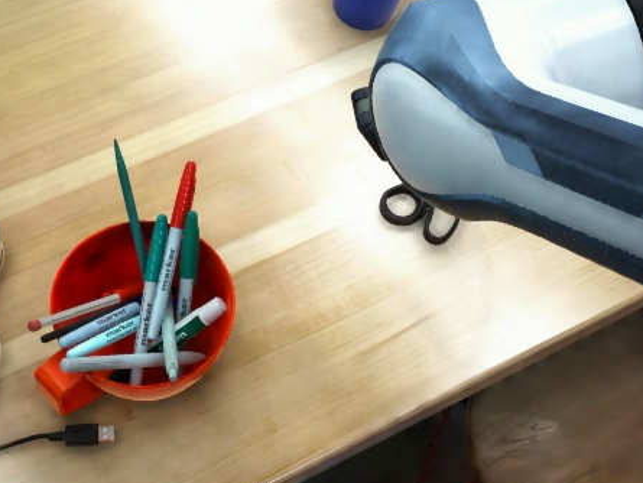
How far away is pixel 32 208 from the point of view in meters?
1.009

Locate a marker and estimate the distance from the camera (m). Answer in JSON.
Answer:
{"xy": [169, 253], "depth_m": 0.914}

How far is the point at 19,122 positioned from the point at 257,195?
22.1 centimetres

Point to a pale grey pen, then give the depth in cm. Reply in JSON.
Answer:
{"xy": [142, 359], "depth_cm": 89.5}

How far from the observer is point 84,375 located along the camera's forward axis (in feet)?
2.867

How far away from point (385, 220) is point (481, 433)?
367 mm

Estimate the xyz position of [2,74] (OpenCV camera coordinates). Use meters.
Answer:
(-0.288, -0.150, 1.064)

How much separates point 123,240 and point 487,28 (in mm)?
504

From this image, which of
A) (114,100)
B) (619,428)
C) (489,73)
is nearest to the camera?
(489,73)

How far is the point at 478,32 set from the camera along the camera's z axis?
49.8 cm

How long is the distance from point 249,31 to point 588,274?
0.386 metres

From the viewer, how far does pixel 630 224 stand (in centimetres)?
43.1

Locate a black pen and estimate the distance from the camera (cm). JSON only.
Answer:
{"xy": [57, 333], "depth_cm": 86.7}

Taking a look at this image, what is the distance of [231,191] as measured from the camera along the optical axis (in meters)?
1.039

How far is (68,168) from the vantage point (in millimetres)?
1030

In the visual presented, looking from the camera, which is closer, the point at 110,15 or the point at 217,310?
the point at 217,310

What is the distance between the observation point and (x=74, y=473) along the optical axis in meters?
0.914

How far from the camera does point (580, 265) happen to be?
104.6 centimetres

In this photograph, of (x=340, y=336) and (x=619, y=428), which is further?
(x=619, y=428)

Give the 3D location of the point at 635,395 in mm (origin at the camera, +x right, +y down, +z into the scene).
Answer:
(356, 175, 1341)
